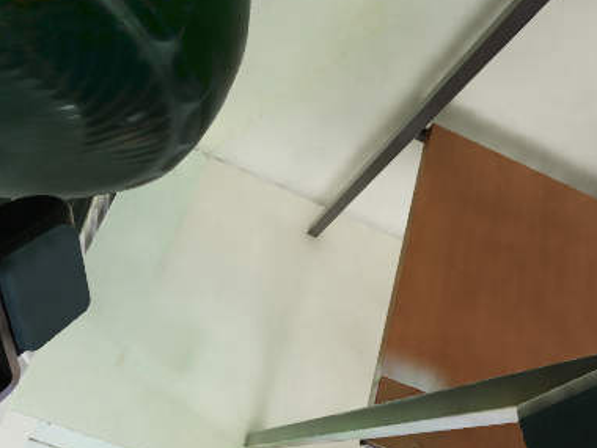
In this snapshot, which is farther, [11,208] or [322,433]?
[322,433]

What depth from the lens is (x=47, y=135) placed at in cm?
35.5

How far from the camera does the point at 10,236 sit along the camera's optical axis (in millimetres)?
104

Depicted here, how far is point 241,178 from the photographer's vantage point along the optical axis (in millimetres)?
967

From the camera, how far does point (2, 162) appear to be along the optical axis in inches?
15.66

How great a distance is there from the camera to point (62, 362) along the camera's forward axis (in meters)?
0.76

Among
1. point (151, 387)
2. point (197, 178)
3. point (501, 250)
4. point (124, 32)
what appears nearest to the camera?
point (124, 32)

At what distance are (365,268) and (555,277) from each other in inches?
15.21

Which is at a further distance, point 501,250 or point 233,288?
point 233,288

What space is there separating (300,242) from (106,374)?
378 millimetres

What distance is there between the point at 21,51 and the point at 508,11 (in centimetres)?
41.9

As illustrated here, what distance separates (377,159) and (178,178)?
0.36m

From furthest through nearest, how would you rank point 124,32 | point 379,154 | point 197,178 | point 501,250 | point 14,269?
point 197,178, point 379,154, point 501,250, point 124,32, point 14,269

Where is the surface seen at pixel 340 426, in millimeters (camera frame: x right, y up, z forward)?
(37, -180, 489)

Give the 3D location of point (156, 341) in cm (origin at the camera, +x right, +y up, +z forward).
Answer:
(-21.1, -17.5, 81.1)

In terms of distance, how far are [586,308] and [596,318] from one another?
0.58 inches

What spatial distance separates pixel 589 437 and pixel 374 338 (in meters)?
0.82

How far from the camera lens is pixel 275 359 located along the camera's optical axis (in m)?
0.86

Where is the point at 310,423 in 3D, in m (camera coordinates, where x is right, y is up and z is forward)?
(0.012, -0.206, 0.565)

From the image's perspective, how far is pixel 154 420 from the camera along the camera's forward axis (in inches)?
30.25

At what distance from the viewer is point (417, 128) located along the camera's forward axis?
0.66 meters

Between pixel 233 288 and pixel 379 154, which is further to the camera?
pixel 233 288

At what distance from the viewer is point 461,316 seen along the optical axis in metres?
0.57
